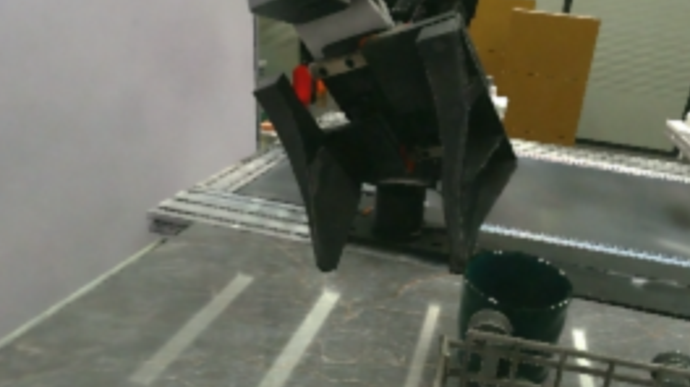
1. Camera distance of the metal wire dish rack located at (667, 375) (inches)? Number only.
10.8
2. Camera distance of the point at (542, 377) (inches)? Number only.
14.8
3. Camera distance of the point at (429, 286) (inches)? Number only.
20.3
